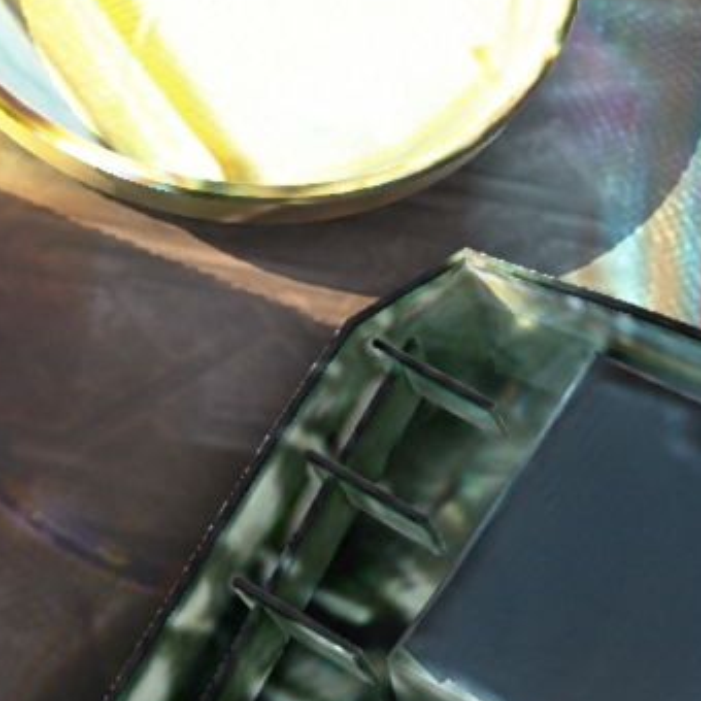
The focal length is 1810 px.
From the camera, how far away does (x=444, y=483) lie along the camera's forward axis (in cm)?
30.4

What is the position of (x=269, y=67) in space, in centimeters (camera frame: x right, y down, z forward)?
(-1.5, -5.2, 33.2)

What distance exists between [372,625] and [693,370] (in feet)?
0.211

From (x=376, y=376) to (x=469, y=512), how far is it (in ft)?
0.089

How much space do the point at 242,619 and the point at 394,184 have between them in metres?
0.083

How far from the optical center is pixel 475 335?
307 mm

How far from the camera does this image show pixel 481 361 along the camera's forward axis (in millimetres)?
310

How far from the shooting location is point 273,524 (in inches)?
11.26

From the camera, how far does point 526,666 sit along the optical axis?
9.44 inches

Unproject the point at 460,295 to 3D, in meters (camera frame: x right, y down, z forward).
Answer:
(0.018, -0.009, 0.301)

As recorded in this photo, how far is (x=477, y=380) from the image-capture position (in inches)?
12.23

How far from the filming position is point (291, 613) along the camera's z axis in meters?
0.268

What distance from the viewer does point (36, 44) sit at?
32.4cm

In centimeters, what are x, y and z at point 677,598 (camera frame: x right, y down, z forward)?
(4.3, 3.3, 24.1)

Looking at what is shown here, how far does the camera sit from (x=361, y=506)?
0.286m

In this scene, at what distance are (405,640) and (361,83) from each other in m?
0.124
